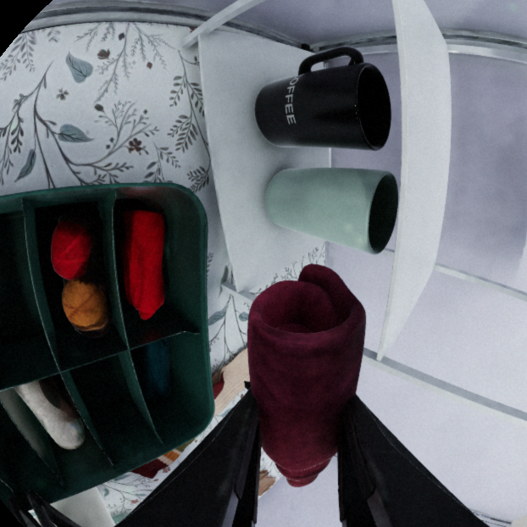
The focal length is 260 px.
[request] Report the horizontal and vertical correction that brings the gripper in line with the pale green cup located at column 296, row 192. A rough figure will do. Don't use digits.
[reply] left zero centimetres; up five centimetres
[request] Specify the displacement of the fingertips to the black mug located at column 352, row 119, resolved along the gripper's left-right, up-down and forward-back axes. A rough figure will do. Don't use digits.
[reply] right four centimetres; up twelve centimetres; forward fourteen centimetres
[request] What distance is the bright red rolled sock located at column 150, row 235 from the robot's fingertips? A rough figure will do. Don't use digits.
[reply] sixteen centimetres
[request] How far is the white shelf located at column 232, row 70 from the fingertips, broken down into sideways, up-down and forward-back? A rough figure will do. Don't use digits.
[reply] left six centimetres; up eighteen centimetres; forward nineteen centimetres
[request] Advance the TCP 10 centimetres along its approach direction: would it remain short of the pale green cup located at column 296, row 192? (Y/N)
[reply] Y
